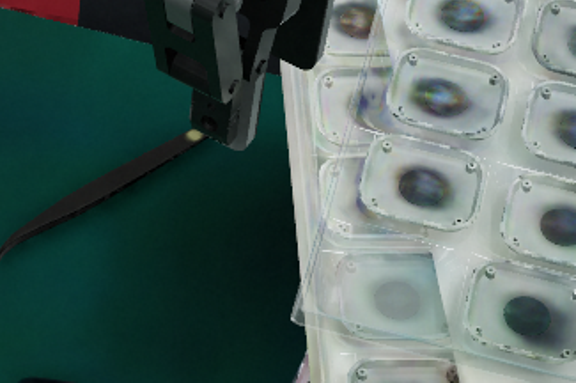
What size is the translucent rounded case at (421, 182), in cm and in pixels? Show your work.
Actual size ≈ 4.2 cm
Edge pixels: (363, 168), (481, 197)
Apparent size = sqrt((481 - 363)^2 + (197 - 168)^2) = 122 px
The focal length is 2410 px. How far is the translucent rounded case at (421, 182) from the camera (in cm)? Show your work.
Depth = focal length * actual size / apparent size = 2410 * 4.2 / 122 = 83.0 cm
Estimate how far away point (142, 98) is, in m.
1.08
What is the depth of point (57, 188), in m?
1.04
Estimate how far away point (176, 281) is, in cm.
101.0
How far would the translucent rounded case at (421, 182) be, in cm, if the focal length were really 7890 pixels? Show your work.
Depth = focal length * actual size / apparent size = 7890 * 4.2 / 122 = 271.6 cm
